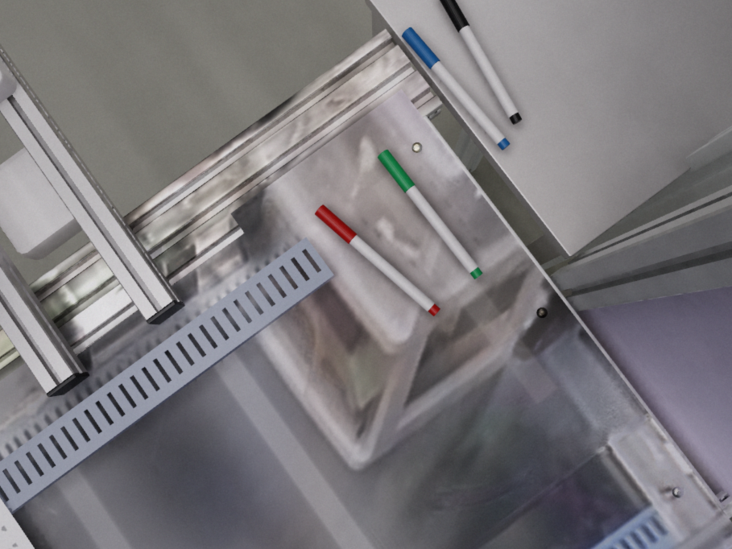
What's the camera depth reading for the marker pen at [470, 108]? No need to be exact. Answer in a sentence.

The marker pen at [470, 108] lies at roughly 25 inches from the camera.

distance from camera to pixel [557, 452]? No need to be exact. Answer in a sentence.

The estimated depth of pixel [557, 452] from the camera is 25 inches.

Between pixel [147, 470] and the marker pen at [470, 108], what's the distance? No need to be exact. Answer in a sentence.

The actual distance between pixel [147, 470] and the marker pen at [470, 108] is close to 17 inches.

